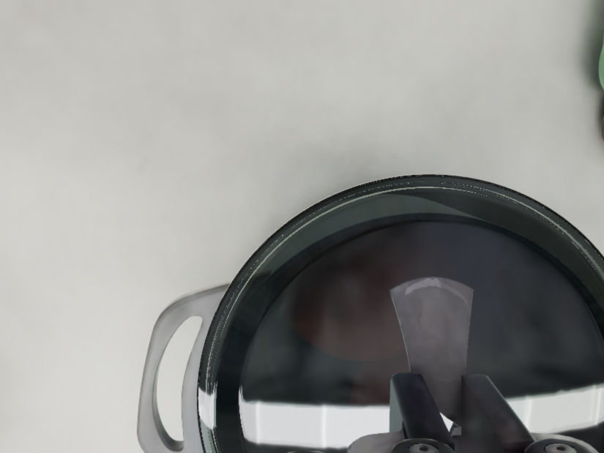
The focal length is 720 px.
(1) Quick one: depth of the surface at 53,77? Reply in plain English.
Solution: Estimated at 0.252 m.
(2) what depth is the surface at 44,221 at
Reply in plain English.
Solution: Its depth is about 0.260 m.
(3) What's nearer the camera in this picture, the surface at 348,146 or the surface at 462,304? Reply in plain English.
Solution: The nearer one is the surface at 462,304.
